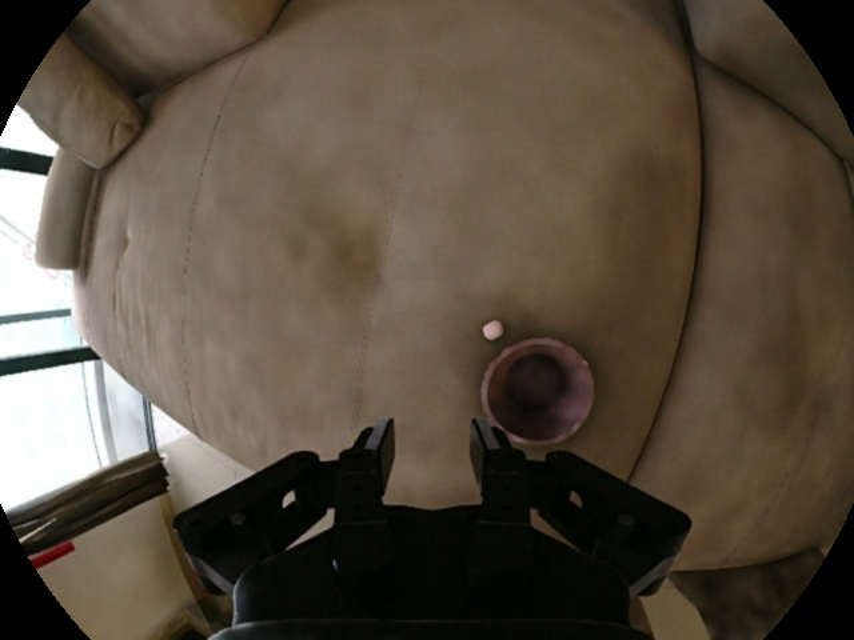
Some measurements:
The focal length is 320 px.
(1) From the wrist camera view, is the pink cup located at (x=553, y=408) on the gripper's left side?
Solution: nope
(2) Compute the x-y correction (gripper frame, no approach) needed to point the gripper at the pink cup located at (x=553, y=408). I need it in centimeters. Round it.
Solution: It's 10 cm right and 2 cm down.
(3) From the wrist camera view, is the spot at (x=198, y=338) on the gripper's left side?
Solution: yep
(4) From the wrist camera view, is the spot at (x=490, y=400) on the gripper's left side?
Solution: nope
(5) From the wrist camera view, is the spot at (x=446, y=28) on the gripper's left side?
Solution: nope
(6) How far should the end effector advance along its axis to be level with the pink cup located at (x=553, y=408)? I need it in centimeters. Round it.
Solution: Close to 10 cm.
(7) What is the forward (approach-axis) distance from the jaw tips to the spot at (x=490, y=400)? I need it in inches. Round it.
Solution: 3 in from the fingertips.
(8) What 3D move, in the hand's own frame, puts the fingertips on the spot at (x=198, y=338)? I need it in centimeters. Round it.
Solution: Move the gripper 30 cm left, 2 cm up and 19 cm forward.
